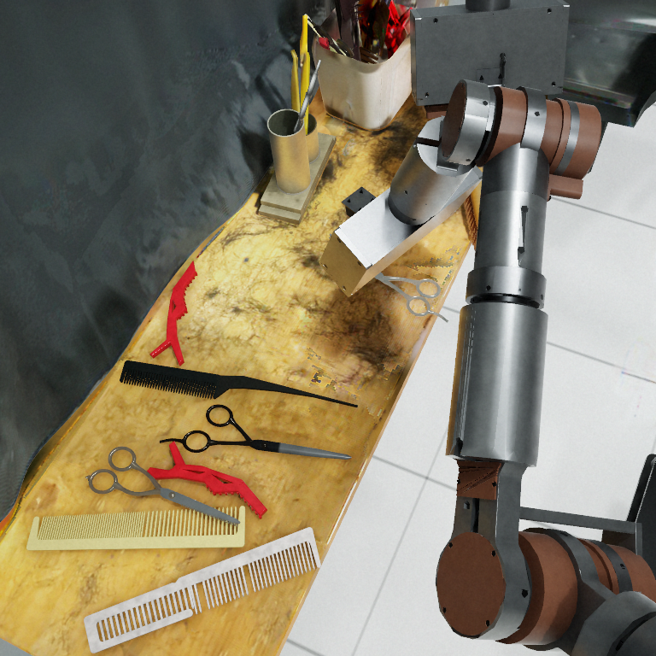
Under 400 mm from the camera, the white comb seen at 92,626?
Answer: no
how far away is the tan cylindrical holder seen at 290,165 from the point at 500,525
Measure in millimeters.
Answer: roughly 484 mm
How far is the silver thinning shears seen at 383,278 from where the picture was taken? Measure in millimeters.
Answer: roughly 831 mm
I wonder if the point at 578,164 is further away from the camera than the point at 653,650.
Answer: yes
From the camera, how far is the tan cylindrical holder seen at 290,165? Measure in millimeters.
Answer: roughly 839 mm
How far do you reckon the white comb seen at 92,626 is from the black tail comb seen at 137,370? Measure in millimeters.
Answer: roughly 244 mm
